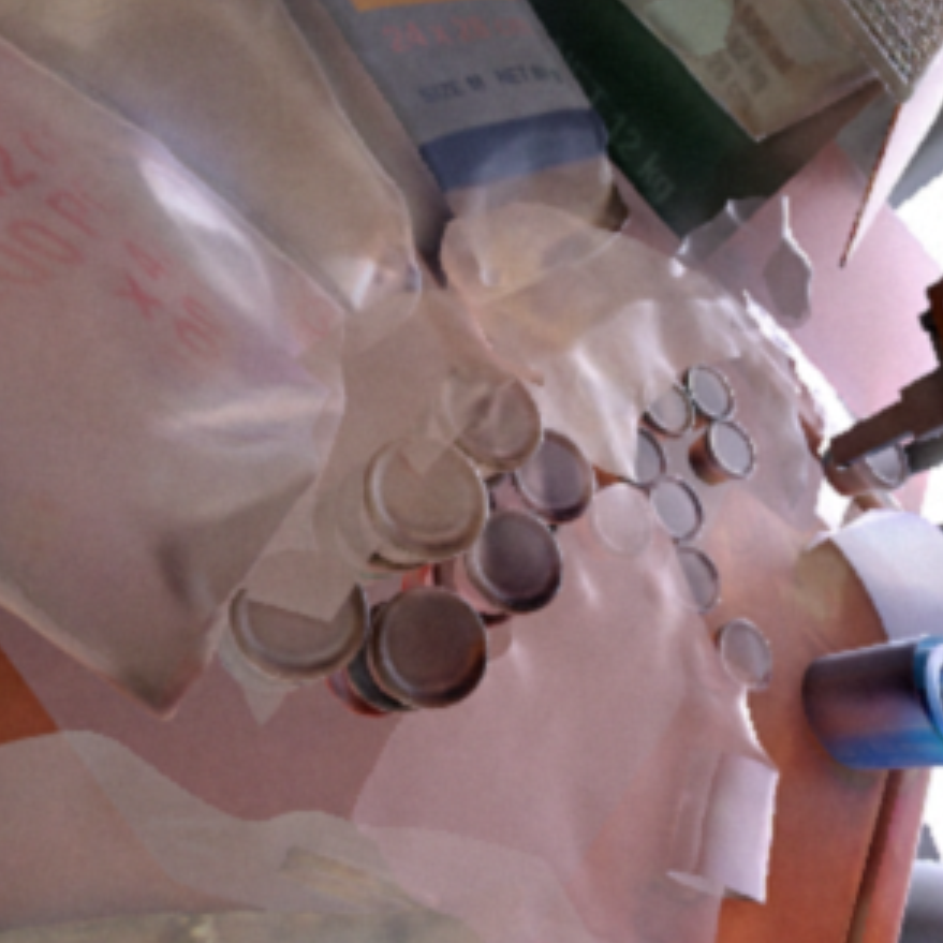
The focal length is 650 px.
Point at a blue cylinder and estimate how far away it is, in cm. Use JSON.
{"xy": [883, 709], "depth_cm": 35.0}
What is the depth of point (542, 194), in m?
0.364
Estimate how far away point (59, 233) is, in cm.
17.3
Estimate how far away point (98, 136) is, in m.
0.217
